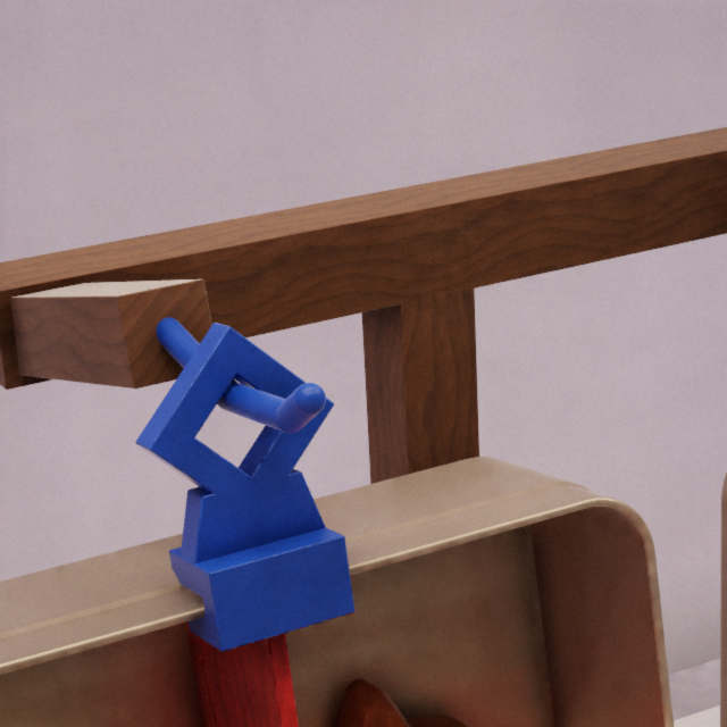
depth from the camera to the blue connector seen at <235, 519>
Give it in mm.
382 millimeters
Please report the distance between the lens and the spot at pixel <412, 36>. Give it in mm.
787 millimeters
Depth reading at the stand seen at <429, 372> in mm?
540 millimeters
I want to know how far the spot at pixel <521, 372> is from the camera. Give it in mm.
882 millimeters
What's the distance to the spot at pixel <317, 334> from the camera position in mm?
821 millimeters
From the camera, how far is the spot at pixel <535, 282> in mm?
868 millimeters
